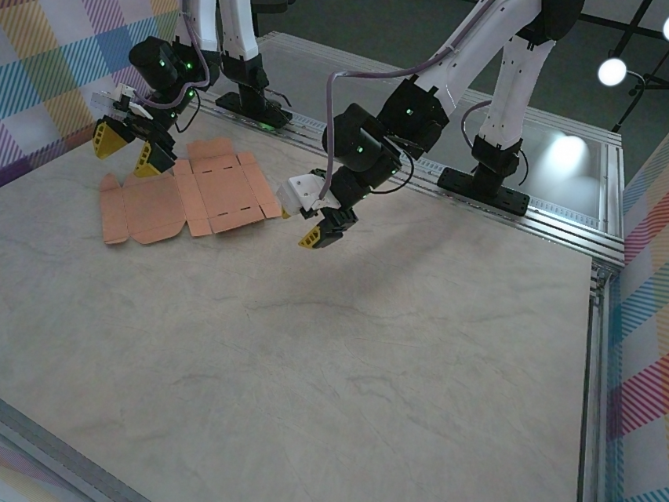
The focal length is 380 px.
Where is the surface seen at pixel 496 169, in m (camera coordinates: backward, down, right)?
(-0.719, -0.160, 0.317)

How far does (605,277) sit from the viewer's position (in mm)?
766

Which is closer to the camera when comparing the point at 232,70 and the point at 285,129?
the point at 232,70

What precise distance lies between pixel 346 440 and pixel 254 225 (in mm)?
428

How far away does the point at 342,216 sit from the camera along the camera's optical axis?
0.551 metres

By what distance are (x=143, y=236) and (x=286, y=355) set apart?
359 mm

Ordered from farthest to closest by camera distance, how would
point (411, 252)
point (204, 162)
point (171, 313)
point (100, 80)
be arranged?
point (100, 80), point (204, 162), point (411, 252), point (171, 313)

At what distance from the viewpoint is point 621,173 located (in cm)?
95.5

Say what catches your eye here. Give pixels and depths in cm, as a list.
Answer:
- unfolded pinkish-brown cardboard box [148, 205]: 76.7 cm

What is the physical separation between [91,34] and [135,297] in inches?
26.14

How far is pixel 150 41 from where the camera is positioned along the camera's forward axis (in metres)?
0.673

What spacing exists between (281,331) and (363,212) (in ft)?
1.042

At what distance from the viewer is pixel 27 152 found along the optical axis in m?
0.875

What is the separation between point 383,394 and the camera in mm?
540

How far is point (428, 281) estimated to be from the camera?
0.681 metres

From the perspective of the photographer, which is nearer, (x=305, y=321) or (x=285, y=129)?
(x=305, y=321)

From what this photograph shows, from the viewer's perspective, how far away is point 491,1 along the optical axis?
0.464 m

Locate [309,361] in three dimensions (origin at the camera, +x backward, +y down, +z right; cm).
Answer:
(-56.9, 16.6, -3.6)
